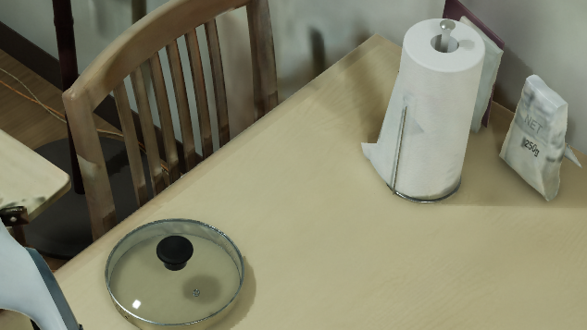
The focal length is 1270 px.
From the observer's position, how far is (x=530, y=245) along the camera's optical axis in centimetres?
200.0

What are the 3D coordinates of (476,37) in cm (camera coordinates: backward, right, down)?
(-190.3, 27.3, -19.1)

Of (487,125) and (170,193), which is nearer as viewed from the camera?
(170,193)

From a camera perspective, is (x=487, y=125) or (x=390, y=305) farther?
(x=487, y=125)

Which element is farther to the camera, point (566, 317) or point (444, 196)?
point (444, 196)

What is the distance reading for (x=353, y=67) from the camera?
2.274 metres

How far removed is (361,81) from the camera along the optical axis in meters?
2.249

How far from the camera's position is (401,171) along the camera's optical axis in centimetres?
202.0

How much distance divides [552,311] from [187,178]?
0.615 meters

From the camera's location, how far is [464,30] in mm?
1914

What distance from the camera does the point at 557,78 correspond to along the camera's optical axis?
213.4 cm

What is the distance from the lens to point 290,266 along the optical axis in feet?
6.393

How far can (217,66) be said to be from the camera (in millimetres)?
2346

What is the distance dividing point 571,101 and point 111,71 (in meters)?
0.774

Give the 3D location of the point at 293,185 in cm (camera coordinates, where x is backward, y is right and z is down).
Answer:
(-206.8, 0.1, 3.3)

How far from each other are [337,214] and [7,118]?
1.469 m

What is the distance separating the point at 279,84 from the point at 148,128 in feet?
1.564
